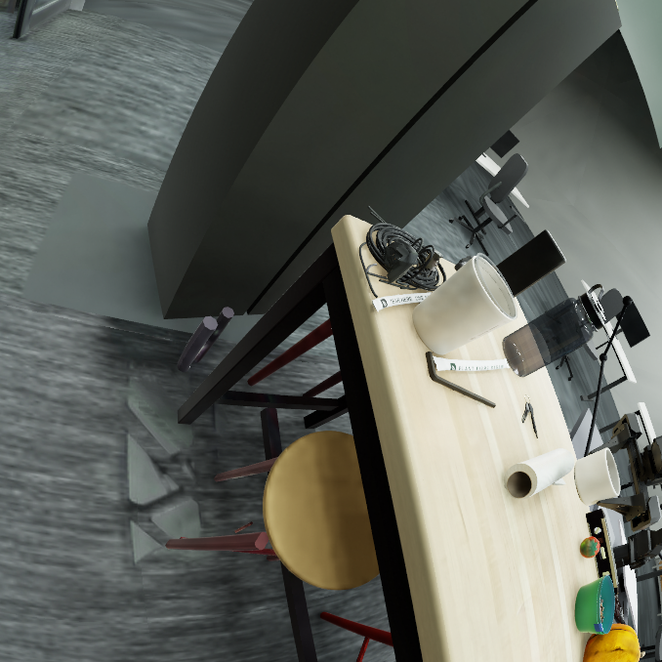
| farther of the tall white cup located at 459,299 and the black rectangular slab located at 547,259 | The black rectangular slab |
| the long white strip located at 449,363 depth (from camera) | 49.7cm |
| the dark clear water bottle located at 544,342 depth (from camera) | 59.1cm |
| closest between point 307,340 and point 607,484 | Point 607,484 |
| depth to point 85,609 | 67.5cm |
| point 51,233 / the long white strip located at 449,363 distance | 151.5cm |
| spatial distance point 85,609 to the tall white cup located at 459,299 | 122.5cm |
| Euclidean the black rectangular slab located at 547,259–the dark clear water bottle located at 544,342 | 16.5cm |
